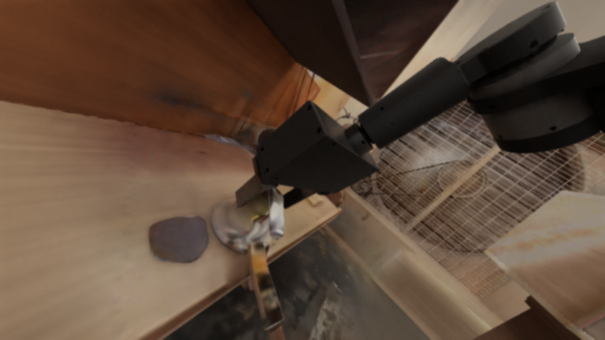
whats closer to the camera the spot at pixel (x=146, y=329) or the spot at pixel (x=157, y=242)
[1] the spot at pixel (x=146, y=329)
[2] the spot at pixel (x=157, y=242)
1
Is it more than 0.61 m from the camera to the shiny silver disc located at (x=242, y=234)?
[1] Yes
[2] No
2
How much distance separates the camera from the spot at pixel (x=324, y=157)?
[1] 0.174 m
[2] 0.116 m
1
please estimate depth for the spot at pixel (x=167, y=156)
[1] 0.341 m
[2] 0.697 m
1
What's the z-distance of the spot at pixel (x=24, y=301) from the camera?
[1] 0.187 m
[2] 0.129 m
[3] 0.274 m
[4] 0.088 m
2
Need to know the nearer one: the spot at pixel (x=76, y=167) or the spot at pixel (x=584, y=209).
[1] the spot at pixel (x=76, y=167)
[2] the spot at pixel (x=584, y=209)
1
